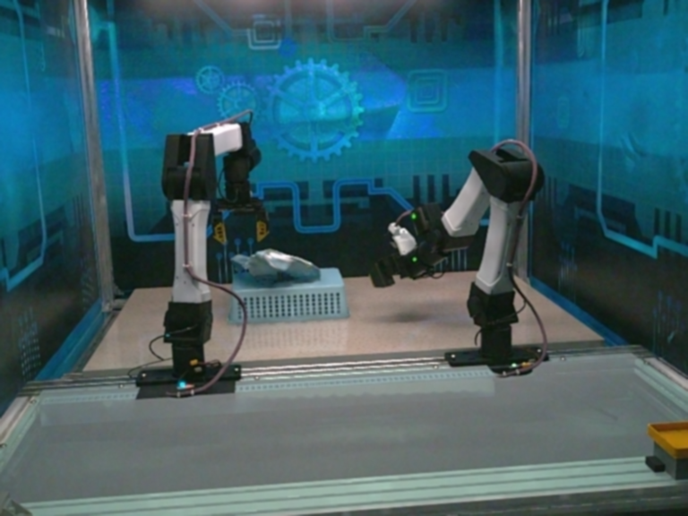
Tell me if the point at (333,2) is farther away than the light blue plastic basket near (254,288). Return a boolean. True
Of the point at (575,197) and the point at (447,503), which has the smaller depth? The point at (447,503)
In terms of distance from the camera, does the point at (332,323) exceed the point at (438,41)? Return a boolean. False
What is the depth value of the point at (454,23)? Round it. About 2.3m
i need the depth for the point at (113,99)
Round it. About 2.2m
So how far is the point at (454,23) from the light blue plastic basket near (254,288)? Round it. About 1.0m
